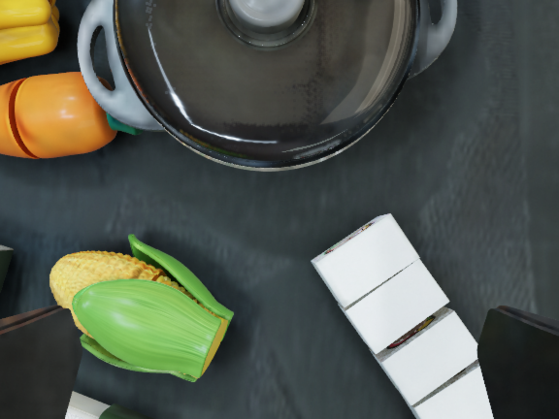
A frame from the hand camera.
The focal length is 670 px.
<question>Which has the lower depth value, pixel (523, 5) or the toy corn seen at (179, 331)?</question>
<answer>The toy corn seen at (179, 331) is in front.</answer>
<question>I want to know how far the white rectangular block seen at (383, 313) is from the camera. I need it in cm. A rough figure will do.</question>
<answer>Approximately 27 centimeters.</answer>
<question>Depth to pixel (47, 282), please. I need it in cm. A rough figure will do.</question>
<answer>I'd say 31 centimeters.</answer>
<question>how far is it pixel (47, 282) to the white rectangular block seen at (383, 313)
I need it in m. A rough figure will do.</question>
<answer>Best guess: 0.15 meters.</answer>
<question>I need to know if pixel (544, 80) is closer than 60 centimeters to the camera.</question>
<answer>Yes</answer>
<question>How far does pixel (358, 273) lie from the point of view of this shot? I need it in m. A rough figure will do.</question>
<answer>Approximately 0.27 meters.</answer>
